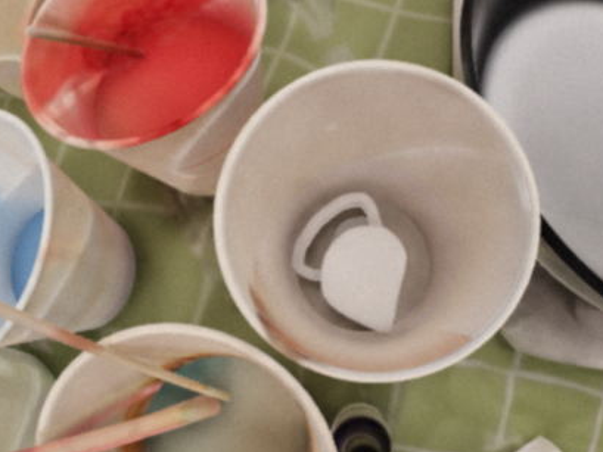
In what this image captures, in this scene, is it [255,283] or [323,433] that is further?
[255,283]

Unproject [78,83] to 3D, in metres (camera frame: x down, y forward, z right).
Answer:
(-0.053, 0.161, -0.080)

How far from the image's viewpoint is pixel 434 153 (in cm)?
14.9

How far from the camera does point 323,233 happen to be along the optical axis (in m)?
0.20

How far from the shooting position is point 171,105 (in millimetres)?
169

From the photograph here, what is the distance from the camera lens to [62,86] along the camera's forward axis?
0.495 ft

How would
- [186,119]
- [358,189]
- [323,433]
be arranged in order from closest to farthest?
1. [323,433]
2. [186,119]
3. [358,189]

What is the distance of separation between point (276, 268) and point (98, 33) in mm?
109

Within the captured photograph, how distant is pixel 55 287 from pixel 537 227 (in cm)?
13.3

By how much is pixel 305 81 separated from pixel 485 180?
57 millimetres

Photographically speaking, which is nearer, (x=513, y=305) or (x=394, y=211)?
(x=513, y=305)

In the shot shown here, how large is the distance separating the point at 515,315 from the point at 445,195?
0.190 ft

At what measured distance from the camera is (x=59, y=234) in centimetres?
13.0

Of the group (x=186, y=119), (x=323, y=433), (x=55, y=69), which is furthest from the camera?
(x=55, y=69)

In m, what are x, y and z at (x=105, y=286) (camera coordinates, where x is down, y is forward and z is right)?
(0.021, 0.173, -0.073)

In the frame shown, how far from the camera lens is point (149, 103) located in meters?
0.17

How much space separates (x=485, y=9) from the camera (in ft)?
0.55

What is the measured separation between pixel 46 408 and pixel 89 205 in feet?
0.25

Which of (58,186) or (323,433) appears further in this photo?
(58,186)

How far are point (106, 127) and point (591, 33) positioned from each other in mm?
208

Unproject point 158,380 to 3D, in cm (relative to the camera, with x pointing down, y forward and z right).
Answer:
(5.2, 15.8, -5.0)

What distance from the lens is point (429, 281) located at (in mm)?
187

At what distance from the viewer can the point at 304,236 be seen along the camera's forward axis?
18.2 centimetres
